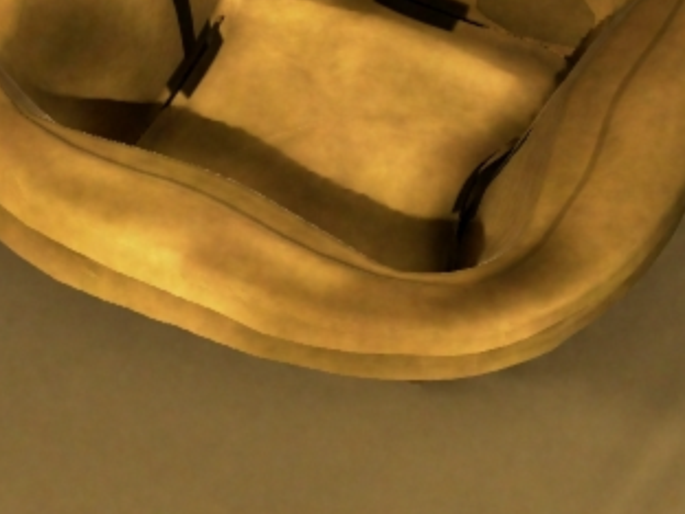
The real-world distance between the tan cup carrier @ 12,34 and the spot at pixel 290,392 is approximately 6.3 cm.
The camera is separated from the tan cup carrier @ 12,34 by 71.9 cm.
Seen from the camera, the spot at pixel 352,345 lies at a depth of 68.2 cm.
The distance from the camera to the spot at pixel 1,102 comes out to 69.8 cm.
